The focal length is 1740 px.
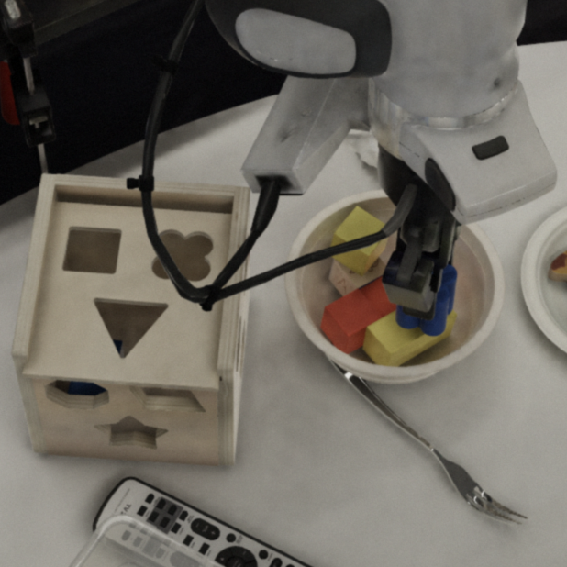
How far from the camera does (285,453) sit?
3.994 feet

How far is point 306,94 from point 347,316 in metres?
0.216

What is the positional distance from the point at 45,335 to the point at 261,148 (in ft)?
0.629

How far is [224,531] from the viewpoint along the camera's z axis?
1.161m

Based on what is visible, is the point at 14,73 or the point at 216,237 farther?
the point at 14,73

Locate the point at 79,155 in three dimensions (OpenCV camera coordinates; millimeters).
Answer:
(-266, -167, 2266)

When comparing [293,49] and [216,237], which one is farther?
[216,237]

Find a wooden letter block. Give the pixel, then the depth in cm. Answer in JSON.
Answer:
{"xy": [348, 277], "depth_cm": 124.7}

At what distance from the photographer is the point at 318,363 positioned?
1255 mm

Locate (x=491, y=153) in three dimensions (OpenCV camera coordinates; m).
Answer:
(0.119, -0.074, 0.995)

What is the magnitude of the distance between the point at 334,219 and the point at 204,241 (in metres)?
0.104

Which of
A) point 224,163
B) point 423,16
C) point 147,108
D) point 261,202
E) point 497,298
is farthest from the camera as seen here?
point 147,108

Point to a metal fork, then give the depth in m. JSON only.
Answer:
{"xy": [451, 468], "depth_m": 1.203}

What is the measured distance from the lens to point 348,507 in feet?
3.927

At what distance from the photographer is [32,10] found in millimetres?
1235

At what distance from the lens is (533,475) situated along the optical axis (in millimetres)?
1212

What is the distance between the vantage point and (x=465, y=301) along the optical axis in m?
1.269

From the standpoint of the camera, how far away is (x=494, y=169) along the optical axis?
99.3 cm

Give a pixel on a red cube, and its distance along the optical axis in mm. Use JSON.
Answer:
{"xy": [350, 327], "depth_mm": 1224}

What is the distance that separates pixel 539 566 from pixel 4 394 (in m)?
0.392
